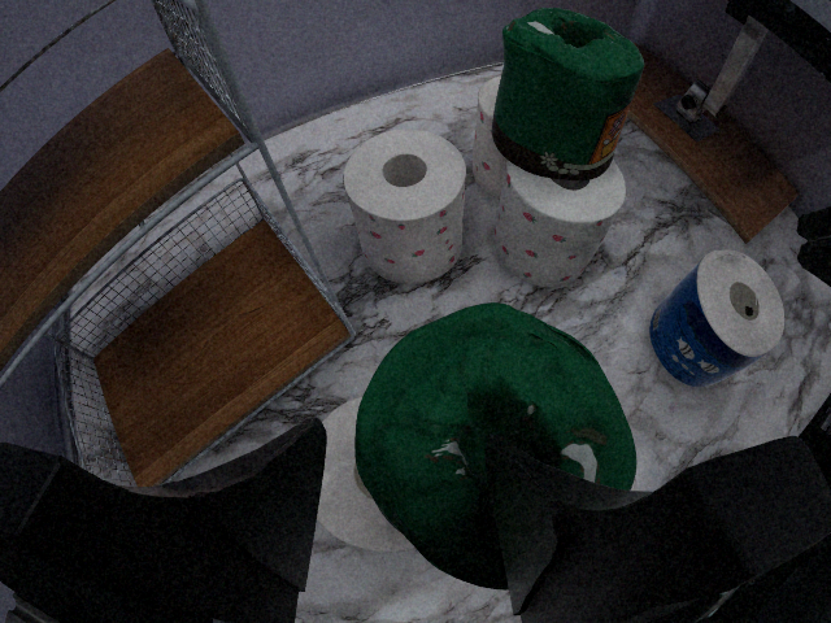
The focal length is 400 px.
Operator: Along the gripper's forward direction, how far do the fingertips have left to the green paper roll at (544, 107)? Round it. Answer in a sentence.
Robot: The fingertips would come level with the green paper roll at (544, 107) after a forward move of 9 inches.
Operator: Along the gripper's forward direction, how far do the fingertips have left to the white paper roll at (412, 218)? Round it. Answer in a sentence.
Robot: The fingertips would come level with the white paper roll at (412, 218) after a forward move of 8 inches.
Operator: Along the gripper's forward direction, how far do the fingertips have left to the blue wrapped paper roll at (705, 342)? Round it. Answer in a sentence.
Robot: The fingertips would come level with the blue wrapped paper roll at (705, 342) after a forward move of 5 inches.
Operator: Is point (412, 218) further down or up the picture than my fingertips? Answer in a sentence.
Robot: In the picture, point (412, 218) appears further up.
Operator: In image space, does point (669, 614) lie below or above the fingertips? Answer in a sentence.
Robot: Point (669, 614) appears below the fingertips in the frame.
